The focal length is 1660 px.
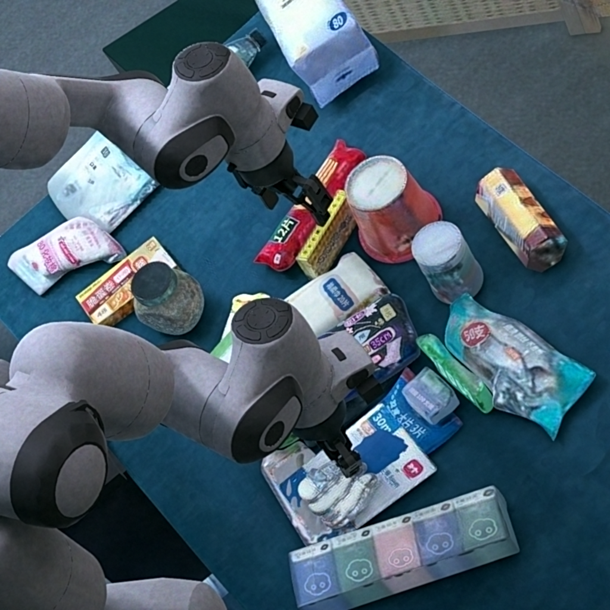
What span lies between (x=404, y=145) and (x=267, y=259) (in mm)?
265

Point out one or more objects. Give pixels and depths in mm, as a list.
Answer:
- red tapered container (391,205): 2224 mm
- tissue box multipack (391,554): 2025 mm

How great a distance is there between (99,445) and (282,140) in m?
0.728

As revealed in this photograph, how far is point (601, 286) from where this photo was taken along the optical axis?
2165 millimetres

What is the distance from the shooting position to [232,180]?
2497 millimetres

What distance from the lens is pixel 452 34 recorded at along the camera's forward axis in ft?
11.325

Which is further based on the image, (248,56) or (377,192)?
(248,56)

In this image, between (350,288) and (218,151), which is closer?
(218,151)

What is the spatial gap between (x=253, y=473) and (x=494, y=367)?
357mm

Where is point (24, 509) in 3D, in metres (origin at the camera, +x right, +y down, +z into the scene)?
(-0.246, 0.179, 1.457)

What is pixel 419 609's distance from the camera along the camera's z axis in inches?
79.91

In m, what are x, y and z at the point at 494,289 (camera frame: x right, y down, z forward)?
(0.253, -0.020, 2.224)

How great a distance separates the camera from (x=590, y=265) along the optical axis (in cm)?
218.7

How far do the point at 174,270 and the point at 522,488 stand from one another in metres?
0.604

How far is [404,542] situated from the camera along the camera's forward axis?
2.027m

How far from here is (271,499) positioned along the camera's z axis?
7.175 feet

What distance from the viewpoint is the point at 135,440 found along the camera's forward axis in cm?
231.8

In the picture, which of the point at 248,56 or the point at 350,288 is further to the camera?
the point at 248,56
